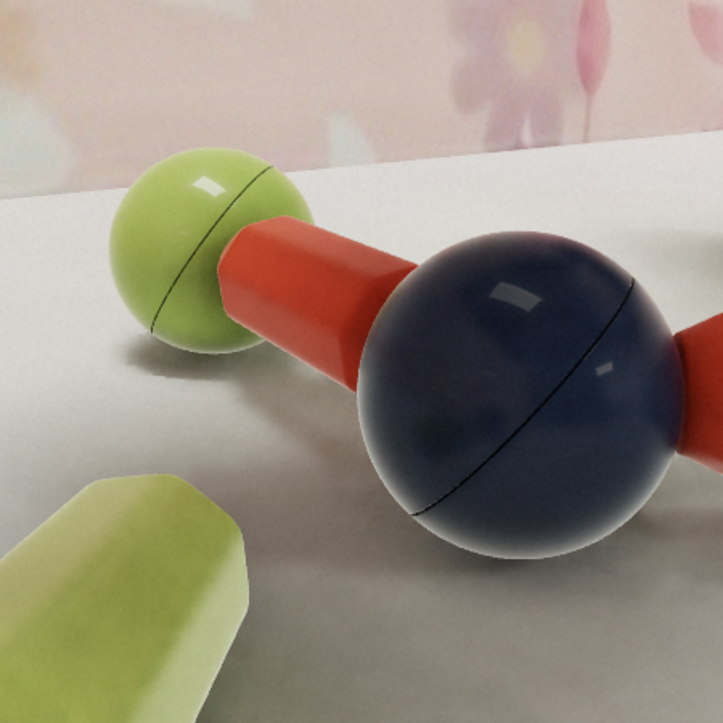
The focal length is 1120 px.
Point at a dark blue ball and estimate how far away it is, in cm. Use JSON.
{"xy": [579, 432], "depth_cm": 10.4}
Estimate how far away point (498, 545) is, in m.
0.110
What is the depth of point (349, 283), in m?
0.138
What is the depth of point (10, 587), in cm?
7.1
